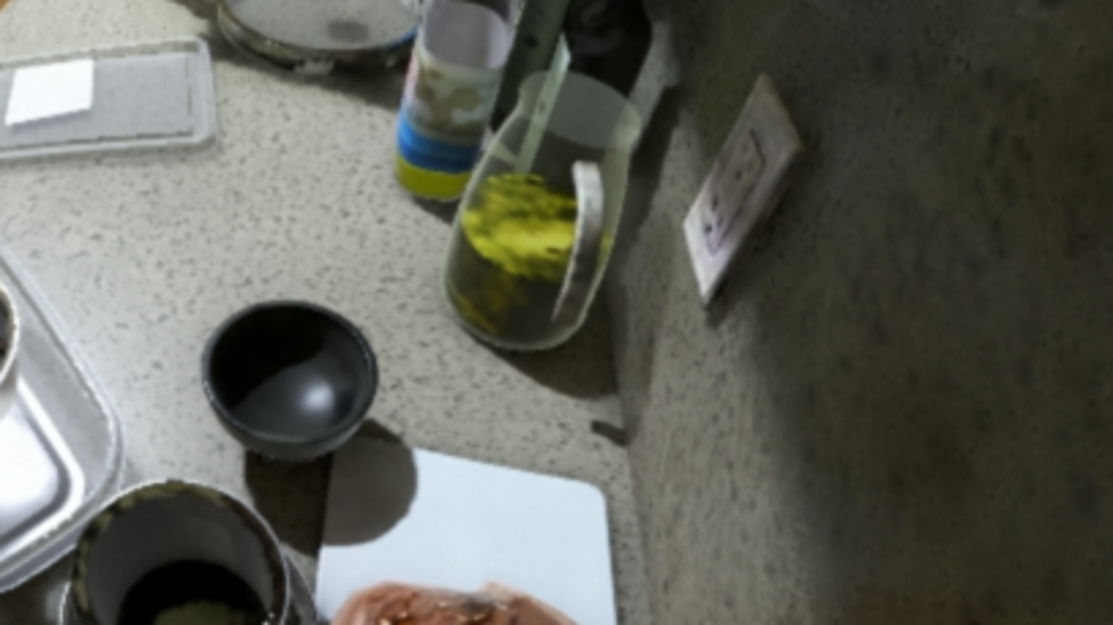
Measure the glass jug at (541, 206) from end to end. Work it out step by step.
Real size ≈ 18.9 cm
Edge pixels: (496, 343), (585, 76)
Size in pixels = √((585 − 496)² + (343 − 76)²) = 281 px
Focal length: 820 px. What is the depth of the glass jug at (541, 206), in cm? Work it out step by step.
Depth = focal length × real size ÷ size in pixels = 820 × 18.9 ÷ 281 = 55.2 cm
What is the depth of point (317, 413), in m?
0.444
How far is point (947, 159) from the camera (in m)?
0.287
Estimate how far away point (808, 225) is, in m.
0.375
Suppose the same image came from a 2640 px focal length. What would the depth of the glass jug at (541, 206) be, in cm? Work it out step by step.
Depth = focal length × real size ÷ size in pixels = 2640 × 18.9 ÷ 281 = 177.6 cm
